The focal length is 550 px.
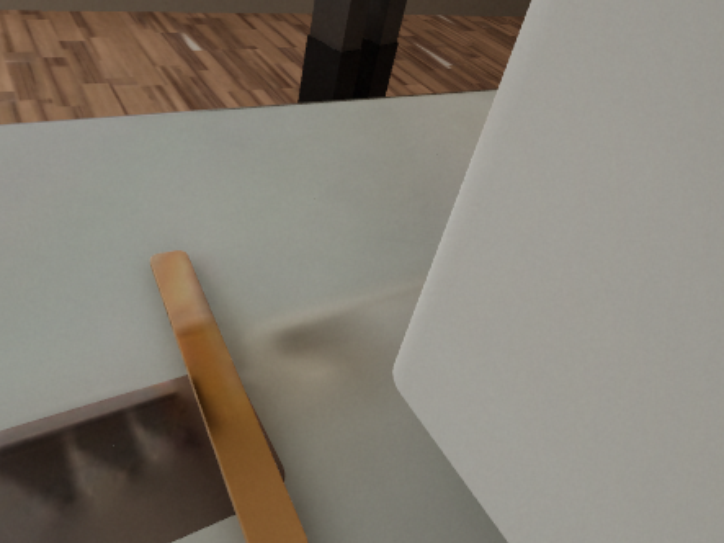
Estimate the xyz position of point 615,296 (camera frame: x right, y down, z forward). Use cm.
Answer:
(4.0, 0.4, 9.1)

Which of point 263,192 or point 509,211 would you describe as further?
point 263,192

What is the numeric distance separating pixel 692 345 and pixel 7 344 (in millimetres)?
147

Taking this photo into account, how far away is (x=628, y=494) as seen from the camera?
9.7cm

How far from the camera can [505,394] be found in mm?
117

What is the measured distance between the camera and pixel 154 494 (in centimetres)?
11.6

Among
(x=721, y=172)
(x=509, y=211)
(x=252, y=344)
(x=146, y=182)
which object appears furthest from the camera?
(x=146, y=182)

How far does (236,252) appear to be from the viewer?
0.180 metres

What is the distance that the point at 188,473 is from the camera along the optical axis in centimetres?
12.1

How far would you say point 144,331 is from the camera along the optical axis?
14.8cm

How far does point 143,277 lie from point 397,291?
0.262 feet

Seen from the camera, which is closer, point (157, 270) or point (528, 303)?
point (528, 303)

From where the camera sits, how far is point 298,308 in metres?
0.167

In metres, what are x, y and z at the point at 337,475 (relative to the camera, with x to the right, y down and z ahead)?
(-0.006, 0.047, 0.129)

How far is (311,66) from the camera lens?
3.021 ft

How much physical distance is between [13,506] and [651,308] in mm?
122

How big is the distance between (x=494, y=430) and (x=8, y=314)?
126 mm
